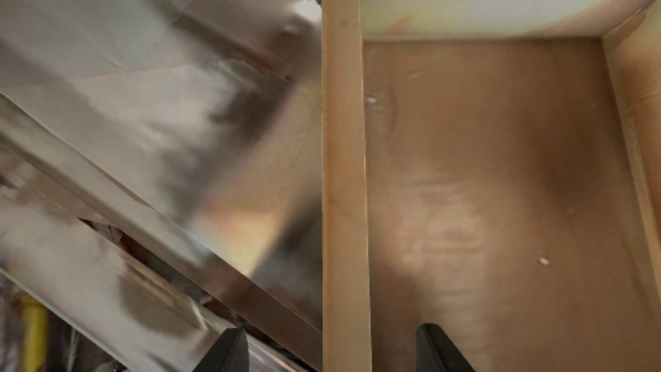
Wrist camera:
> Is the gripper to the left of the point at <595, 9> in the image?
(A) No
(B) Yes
(B)
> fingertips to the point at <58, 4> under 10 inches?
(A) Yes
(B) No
(A)
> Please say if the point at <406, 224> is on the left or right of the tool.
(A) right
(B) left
(A)
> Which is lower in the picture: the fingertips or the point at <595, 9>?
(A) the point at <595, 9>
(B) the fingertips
(B)
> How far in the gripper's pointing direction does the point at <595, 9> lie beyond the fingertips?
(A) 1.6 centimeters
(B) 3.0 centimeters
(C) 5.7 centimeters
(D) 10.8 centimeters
(D)
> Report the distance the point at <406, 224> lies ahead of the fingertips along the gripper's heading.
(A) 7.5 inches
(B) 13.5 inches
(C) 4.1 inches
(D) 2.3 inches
(D)
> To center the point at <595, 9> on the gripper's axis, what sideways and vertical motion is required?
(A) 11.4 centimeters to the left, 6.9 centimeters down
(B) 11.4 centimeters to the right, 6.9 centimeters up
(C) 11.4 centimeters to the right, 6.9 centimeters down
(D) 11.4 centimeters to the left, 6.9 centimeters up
(B)
